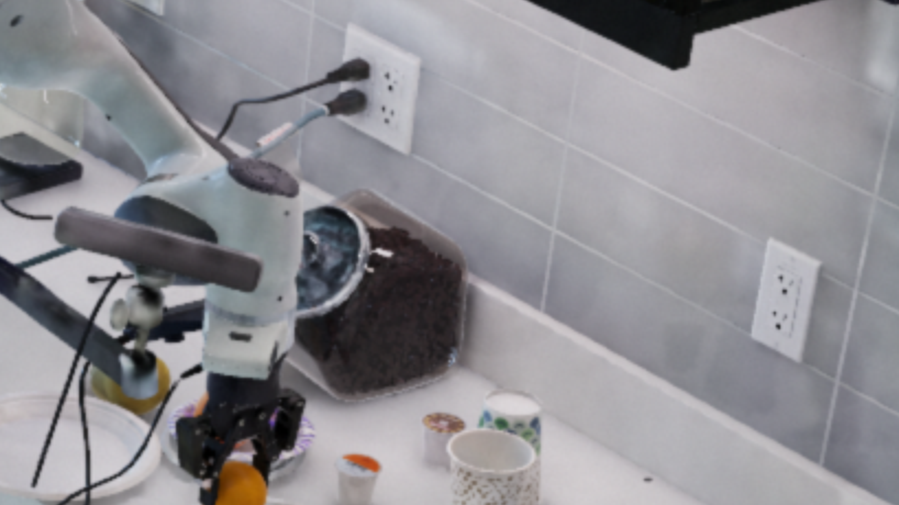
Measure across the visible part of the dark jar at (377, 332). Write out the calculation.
Real span ≈ 21.2 cm
Edges: (359, 401), (410, 213)
Span in the image = √((410 - 359)² + (401 - 213)²) = 195 px
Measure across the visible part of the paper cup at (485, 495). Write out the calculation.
Real span ≈ 7.3 cm
Edges: (450, 495), (523, 495)
Span in the image = 523 - 450 = 73 px
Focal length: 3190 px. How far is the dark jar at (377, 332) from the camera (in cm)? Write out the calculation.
Depth = focal length · real span / span in the image = 3190 · 21.2 / 195 = 346.8 cm
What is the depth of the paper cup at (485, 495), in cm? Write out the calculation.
Depth = focal length · real span / span in the image = 3190 · 7.3 / 73 = 319.0 cm
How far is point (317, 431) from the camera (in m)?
3.415
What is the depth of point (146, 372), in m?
2.640
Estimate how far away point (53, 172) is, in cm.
385.1
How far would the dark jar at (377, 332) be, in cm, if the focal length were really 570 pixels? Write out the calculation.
Depth = focal length · real span / span in the image = 570 · 21.2 / 195 = 62.0 cm
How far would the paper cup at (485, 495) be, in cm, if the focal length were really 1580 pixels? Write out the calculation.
Depth = focal length · real span / span in the image = 1580 · 7.3 / 73 = 158.0 cm
